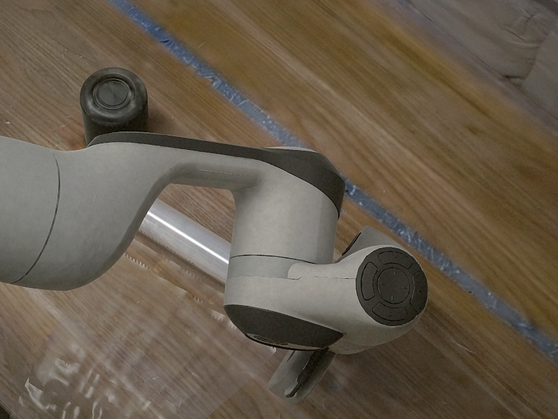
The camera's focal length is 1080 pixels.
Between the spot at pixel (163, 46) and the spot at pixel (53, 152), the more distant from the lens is the spot at pixel (163, 46).
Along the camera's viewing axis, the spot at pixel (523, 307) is 4 feet out.
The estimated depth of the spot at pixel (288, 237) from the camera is 3 feet.
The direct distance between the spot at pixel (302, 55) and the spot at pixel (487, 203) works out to 1 foot.
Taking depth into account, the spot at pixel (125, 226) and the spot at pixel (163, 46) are 2 feet apart.
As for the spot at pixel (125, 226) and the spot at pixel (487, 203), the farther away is the spot at pixel (487, 203).
